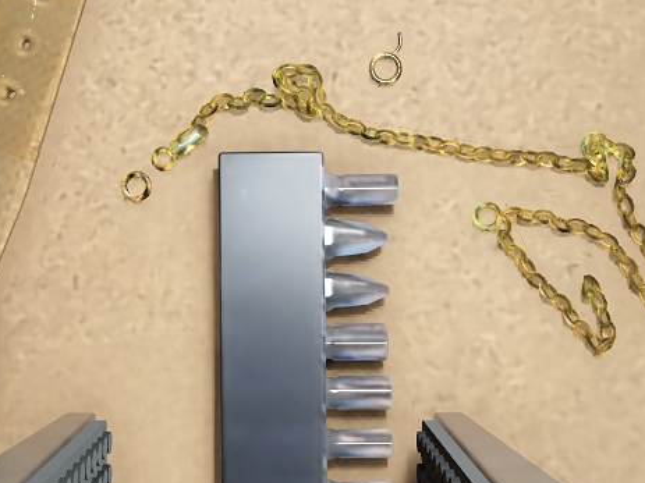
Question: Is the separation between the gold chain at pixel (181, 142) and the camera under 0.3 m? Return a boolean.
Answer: True

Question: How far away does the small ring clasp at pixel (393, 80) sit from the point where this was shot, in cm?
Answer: 16.1

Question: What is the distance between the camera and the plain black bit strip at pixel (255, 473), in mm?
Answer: 152

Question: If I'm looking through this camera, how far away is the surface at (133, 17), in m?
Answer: 0.161

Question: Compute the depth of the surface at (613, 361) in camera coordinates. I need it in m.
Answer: 0.164

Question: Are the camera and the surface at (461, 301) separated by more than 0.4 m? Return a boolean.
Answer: False

